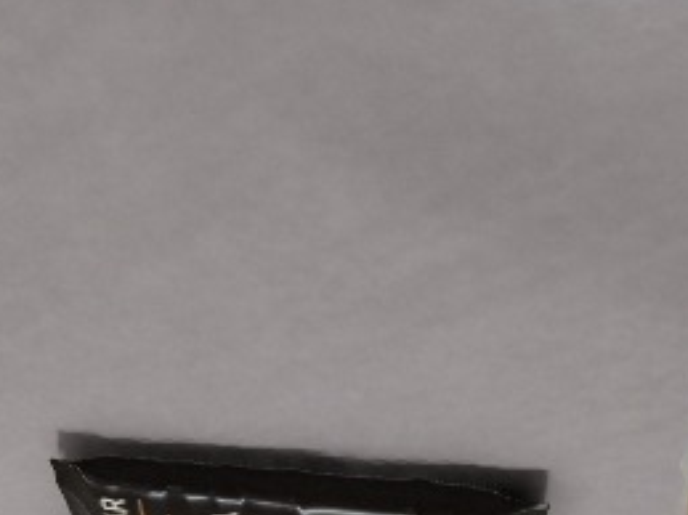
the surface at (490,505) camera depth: 30.7 cm
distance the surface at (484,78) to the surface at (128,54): 6.1 cm
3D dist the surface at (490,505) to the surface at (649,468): 4.1 cm
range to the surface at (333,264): 24.3 cm
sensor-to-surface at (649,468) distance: 30.4 cm
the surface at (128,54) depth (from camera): 19.8 cm
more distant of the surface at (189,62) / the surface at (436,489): the surface at (436,489)
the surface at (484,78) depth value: 19.8 cm
